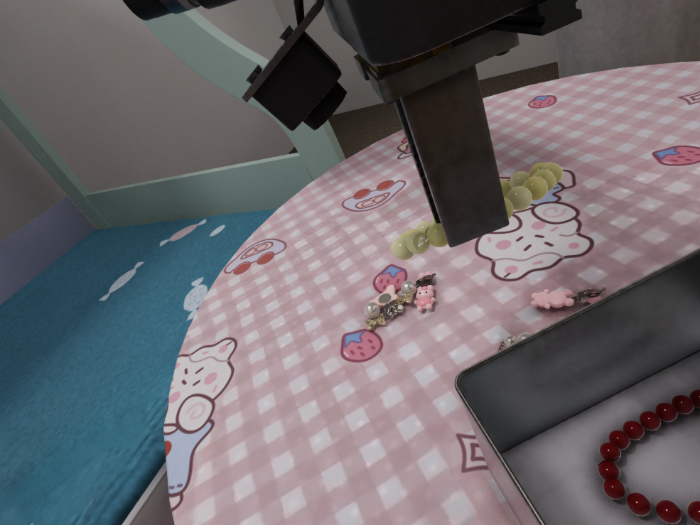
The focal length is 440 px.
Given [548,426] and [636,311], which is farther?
[548,426]

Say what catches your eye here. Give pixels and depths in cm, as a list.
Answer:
- pale yellow bead bracelet [523, 187]: 17.1 cm
- pink triangle charm [391, 307]: 31.1 cm

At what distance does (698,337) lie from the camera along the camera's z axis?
0.206 m

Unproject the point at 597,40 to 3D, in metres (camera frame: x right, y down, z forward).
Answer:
(0.306, -0.273, 0.536)

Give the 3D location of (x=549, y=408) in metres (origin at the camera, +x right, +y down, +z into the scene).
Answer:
(0.093, 0.068, 0.203)

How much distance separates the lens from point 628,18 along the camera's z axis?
0.504 metres

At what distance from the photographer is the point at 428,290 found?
1.009 ft

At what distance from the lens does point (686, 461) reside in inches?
7.07

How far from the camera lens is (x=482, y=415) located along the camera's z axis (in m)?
0.192

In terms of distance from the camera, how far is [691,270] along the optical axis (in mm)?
179

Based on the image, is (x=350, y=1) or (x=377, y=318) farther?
(x=377, y=318)

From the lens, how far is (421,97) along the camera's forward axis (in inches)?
5.28

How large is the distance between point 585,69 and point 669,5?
0.102m

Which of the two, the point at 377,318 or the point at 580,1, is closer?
the point at 377,318

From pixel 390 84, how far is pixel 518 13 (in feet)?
0.129

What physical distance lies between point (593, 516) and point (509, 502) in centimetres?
3.2

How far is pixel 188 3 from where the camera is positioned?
1.261 feet

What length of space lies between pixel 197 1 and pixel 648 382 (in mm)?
429
